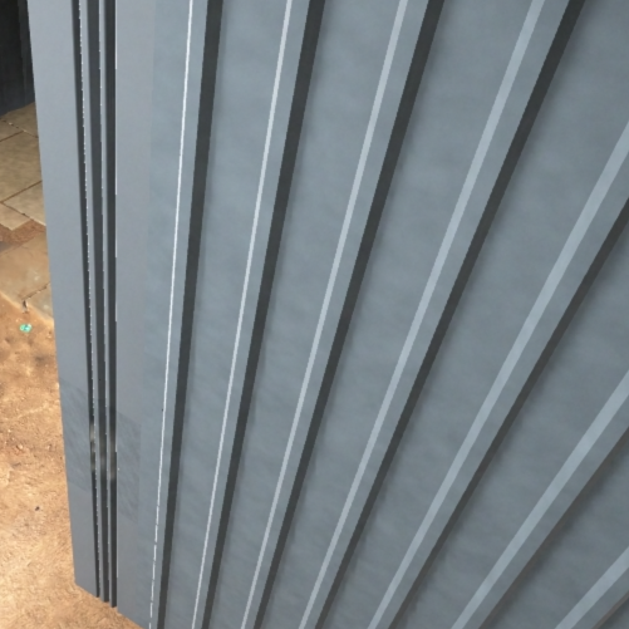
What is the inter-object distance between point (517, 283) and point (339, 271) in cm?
36.0

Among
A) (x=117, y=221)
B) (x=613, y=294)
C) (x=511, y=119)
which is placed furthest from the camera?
(x=117, y=221)

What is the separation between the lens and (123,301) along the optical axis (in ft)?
6.212

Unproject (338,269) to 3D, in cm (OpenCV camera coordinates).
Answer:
(4.9, -9.3, 145.1)

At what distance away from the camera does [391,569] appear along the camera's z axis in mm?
1957

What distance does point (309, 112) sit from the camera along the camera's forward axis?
131.2 cm

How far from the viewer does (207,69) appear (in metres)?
1.353

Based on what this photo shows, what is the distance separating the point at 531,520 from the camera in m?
1.585

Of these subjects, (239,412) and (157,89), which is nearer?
(157,89)

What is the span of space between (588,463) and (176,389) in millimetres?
1082

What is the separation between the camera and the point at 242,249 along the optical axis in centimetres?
157.9

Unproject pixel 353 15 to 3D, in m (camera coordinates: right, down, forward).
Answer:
(0.065, -0.501, 1.174)

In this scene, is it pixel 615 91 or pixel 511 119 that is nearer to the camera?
pixel 615 91

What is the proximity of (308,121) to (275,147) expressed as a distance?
3.37 inches

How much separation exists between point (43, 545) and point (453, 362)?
2576 millimetres

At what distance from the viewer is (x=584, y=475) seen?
1431mm

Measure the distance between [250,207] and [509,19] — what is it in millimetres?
655

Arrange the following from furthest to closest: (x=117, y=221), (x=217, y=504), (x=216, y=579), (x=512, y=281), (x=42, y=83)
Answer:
(x=216, y=579) → (x=217, y=504) → (x=117, y=221) → (x=42, y=83) → (x=512, y=281)

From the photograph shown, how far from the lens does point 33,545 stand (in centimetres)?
326.7

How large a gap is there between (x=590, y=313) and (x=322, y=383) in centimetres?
64.4

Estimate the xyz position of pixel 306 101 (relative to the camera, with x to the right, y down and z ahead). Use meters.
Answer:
(-0.014, -0.396, 1.302)

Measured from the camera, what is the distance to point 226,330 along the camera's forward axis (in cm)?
175.4

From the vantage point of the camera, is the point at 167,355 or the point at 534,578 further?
the point at 167,355
